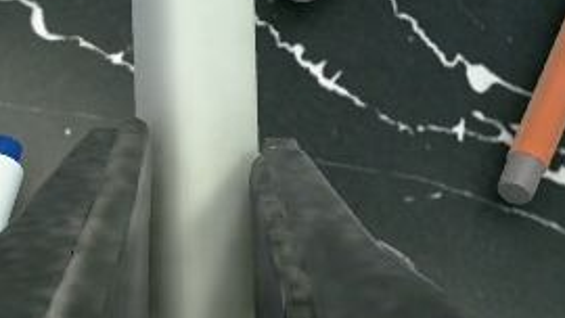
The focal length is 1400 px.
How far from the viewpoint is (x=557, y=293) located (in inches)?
11.75

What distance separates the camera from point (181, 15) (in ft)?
0.460

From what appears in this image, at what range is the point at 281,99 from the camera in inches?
11.75

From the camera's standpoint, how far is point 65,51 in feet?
0.943

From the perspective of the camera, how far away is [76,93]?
284 millimetres

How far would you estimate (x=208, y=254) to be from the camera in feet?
0.470

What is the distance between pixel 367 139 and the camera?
30.1 cm
